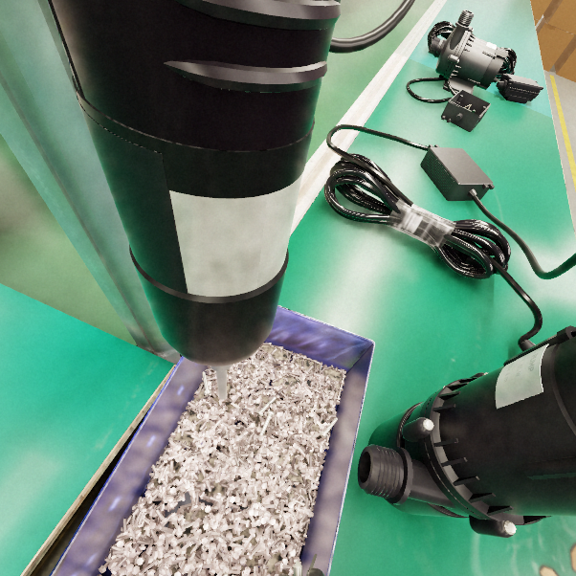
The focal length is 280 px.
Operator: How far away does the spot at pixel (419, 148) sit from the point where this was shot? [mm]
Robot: 545
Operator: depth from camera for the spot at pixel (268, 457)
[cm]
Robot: 18.0
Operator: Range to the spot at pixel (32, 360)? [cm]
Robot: 18.6
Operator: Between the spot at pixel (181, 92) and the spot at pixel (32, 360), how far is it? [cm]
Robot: 22.8
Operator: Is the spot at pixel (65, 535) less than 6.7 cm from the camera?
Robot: no
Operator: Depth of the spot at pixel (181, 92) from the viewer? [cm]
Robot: 3.6
